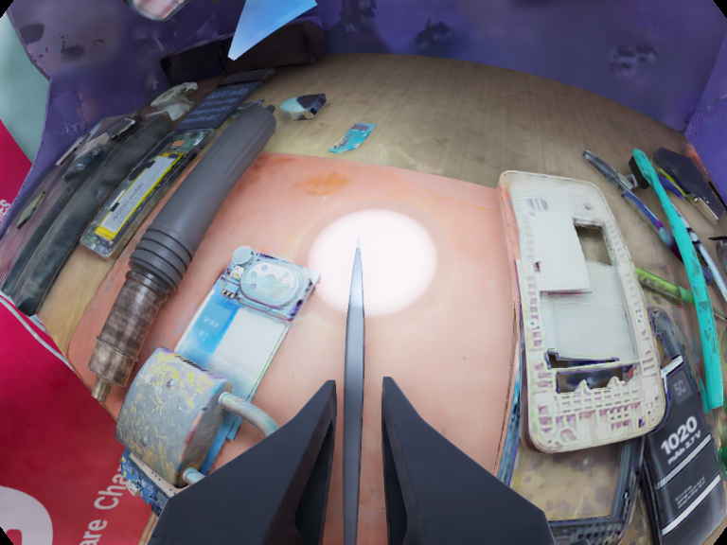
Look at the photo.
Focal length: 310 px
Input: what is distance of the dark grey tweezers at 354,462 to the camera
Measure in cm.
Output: 9.4 centimeters
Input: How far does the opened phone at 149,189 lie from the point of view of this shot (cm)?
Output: 19.7 centimeters
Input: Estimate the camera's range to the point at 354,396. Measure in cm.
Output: 10.6 centimeters
